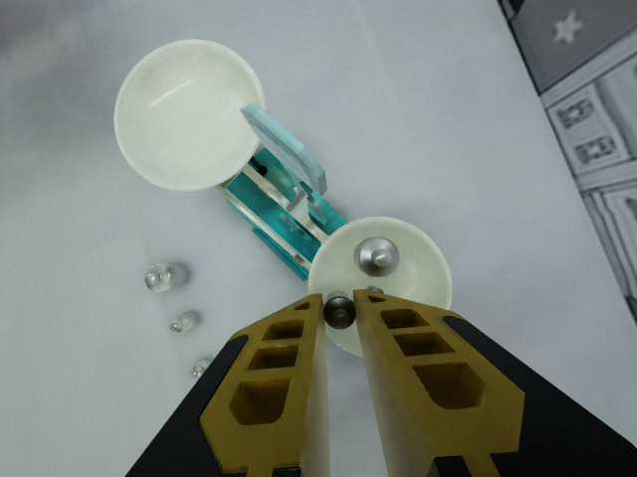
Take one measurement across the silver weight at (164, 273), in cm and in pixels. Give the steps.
True size ≈ 2.2 cm
Edge pixels: (164, 263), (166, 290)
Apparent size = √((166 - 164)² + (290 - 263)²) = 27 px
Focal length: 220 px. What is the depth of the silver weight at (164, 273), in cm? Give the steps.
Depth = focal length × true size / apparent size = 220 × 2.2 / 27 = 17.9 cm
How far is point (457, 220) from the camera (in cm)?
19.1
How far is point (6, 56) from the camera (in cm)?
22.3
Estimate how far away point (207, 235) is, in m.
0.202
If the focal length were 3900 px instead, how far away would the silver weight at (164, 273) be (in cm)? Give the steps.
Depth = focal length × true size / apparent size = 3900 × 2.2 / 27 = 317.8 cm
